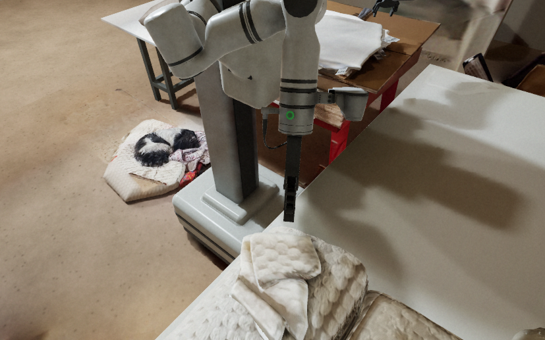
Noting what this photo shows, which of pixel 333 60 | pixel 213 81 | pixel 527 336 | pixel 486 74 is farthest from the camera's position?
pixel 486 74

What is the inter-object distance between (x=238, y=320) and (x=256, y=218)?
3.292 feet

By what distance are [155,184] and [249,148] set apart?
890 millimetres

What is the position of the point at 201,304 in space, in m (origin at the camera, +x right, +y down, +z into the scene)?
(-0.123, 0.234, 0.539)

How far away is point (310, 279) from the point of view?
557mm

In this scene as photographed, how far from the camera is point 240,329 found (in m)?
0.490

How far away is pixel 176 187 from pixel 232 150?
35.09 inches

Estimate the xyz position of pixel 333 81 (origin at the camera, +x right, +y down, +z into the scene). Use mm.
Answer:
(250, -366, 1347)

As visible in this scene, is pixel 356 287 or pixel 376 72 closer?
pixel 356 287

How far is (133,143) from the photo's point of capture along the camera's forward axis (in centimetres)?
219.6

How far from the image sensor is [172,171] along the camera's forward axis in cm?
201.5

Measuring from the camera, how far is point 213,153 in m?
1.367

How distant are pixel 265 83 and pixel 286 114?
18.70 inches

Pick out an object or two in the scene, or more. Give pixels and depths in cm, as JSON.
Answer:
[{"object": "cream dog bed", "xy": [120, 171], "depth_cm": 201.2}, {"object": "small cream cloth", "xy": [263, 285], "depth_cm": 52.9}]

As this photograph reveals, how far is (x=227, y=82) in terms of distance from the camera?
39.53 inches

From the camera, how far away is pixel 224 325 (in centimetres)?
49.4

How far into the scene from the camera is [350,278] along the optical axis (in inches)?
21.86

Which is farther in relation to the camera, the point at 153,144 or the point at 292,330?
the point at 153,144
